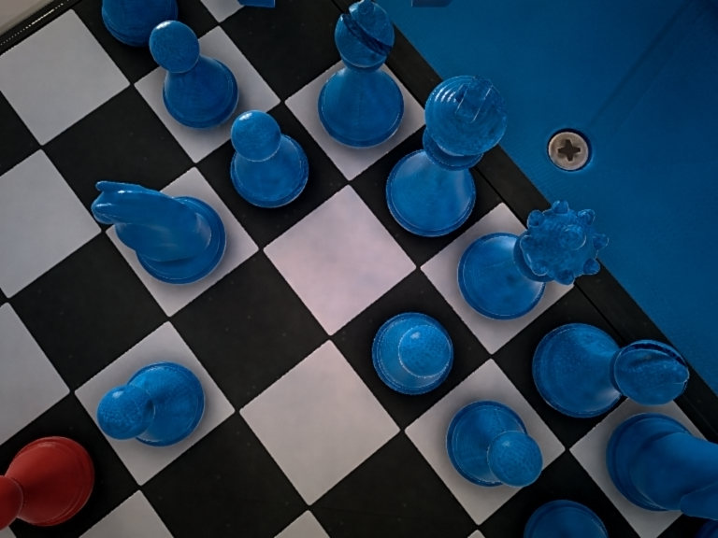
- Depth reading at the blue bishop at <366, 39>, in inches?
- ~3.4 inches
- what depth is the blue knight at <193, 233> at
(in inches)
- ~3.7 inches
- If you stretched a string from the spot at pixel <322, 115> straight to the blue bishop at <366, 39>, how long would it be, in inches?
- ~1.0 inches
- what is distance between the spot at pixel <679, 531> and the blue knight at <193, 233>
(in inches)
- ~4.0 inches
- Camera-to-spot at pixel <72, 328> range, in inches?
- ~4.1 inches
